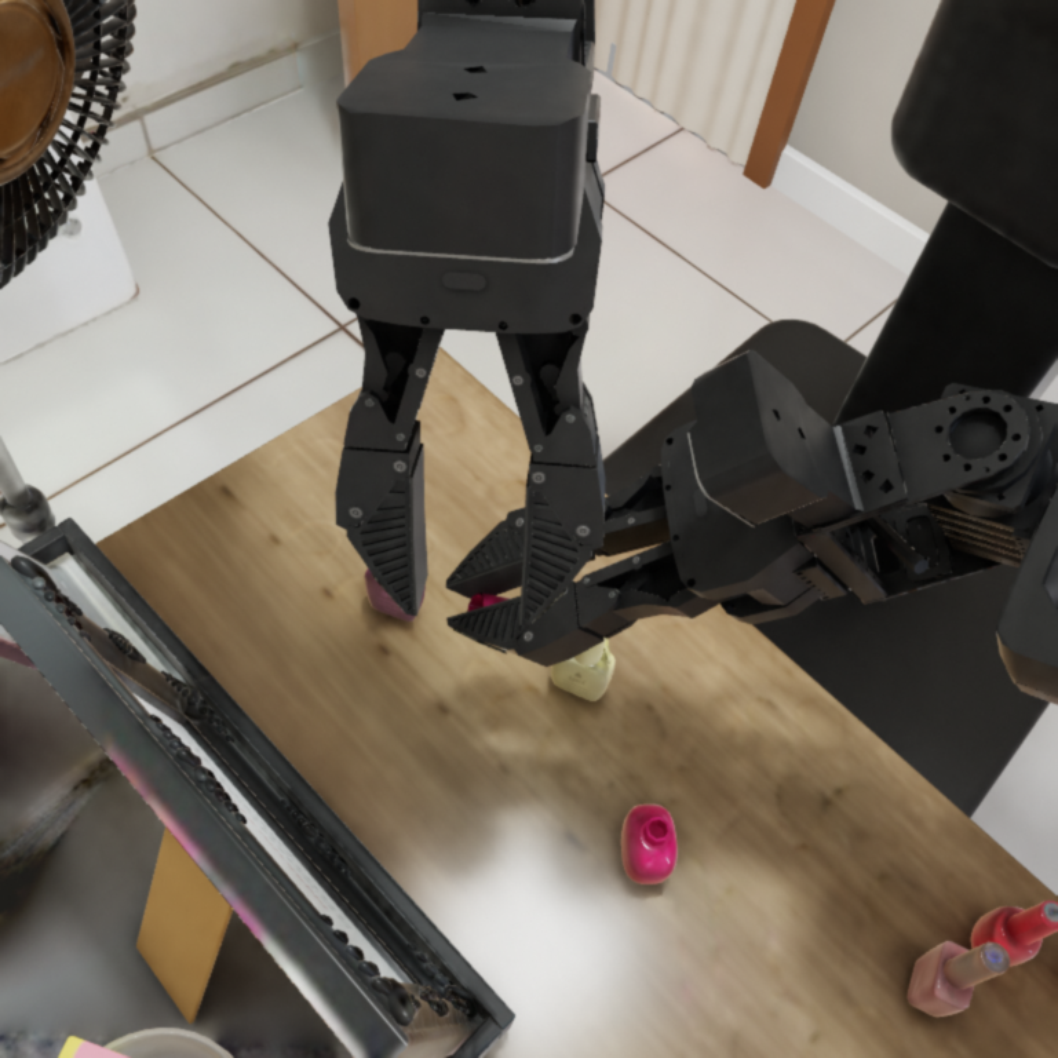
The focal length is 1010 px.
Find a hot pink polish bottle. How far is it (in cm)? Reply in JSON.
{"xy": [644, 857], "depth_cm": 54.5}
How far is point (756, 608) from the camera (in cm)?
44.6
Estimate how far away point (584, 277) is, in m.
0.301
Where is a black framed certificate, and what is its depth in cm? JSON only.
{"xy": [307, 903], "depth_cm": 35.5}
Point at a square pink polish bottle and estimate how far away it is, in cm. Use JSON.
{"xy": [938, 984], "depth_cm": 51.9}
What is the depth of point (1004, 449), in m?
0.360
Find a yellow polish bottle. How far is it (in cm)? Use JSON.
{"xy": [584, 682], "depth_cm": 61.4}
